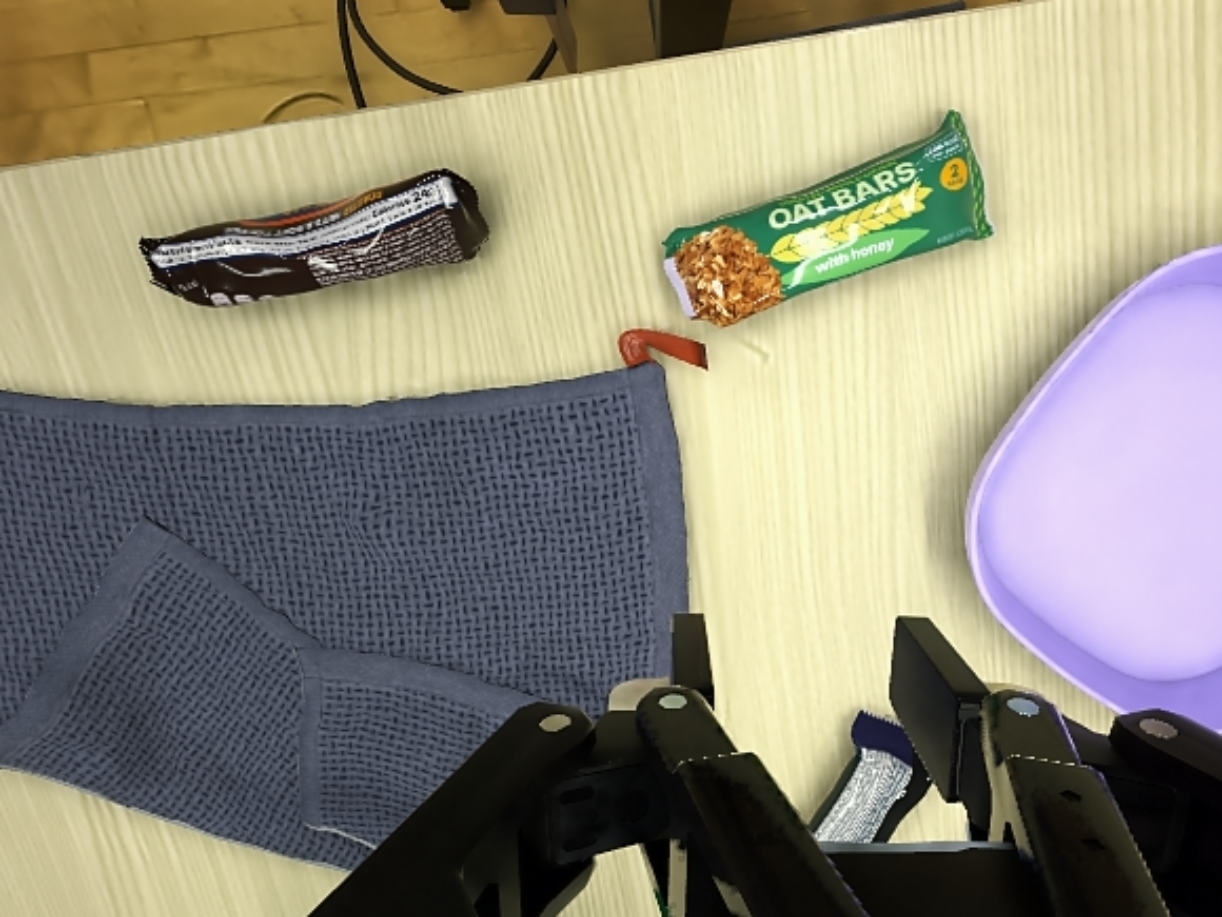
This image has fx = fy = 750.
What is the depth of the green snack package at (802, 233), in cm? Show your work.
True span ≈ 12.8 cm
Endpoints: (670, 282), (982, 168)
Span in pixels = √((982 - 670)² + (282 - 168)²) = 332 px
Depth = focal length · true span / span in pixels = 750 · 12.8 / 332 = 28.9 cm
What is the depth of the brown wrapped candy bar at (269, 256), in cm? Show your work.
True span ≈ 12.9 cm
Endpoints: (151, 284), (477, 209)
Span in pixels = √((477 - 151)² + (284 - 209)²) = 335 px
Depth = focal length · true span / span in pixels = 750 · 12.9 / 335 = 28.9 cm
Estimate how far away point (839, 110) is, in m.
0.292
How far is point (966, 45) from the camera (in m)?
0.288
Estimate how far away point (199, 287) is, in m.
0.283
